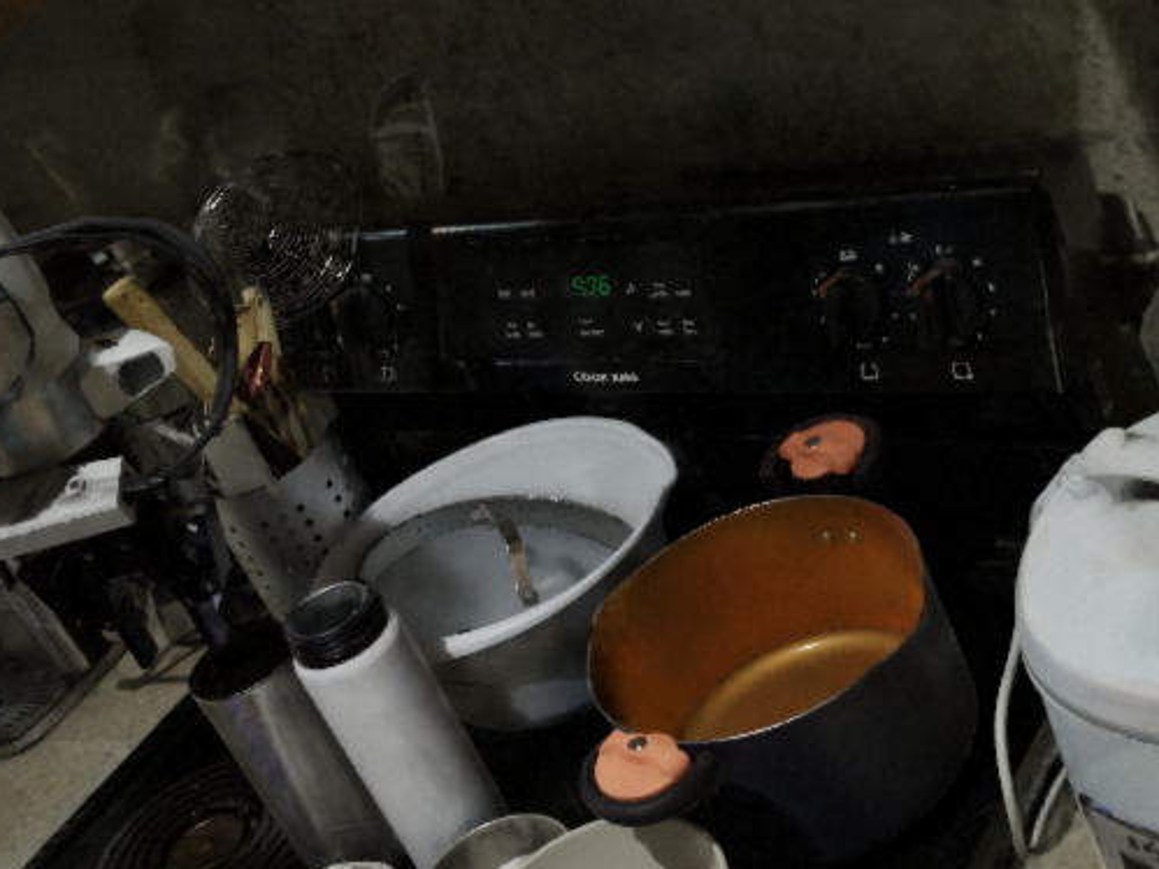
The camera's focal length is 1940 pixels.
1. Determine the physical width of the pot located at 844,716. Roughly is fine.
About 23 centimetres.
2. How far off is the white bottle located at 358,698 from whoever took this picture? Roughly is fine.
About 124 centimetres.
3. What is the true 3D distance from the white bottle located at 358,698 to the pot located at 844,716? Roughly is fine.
About 32 centimetres.
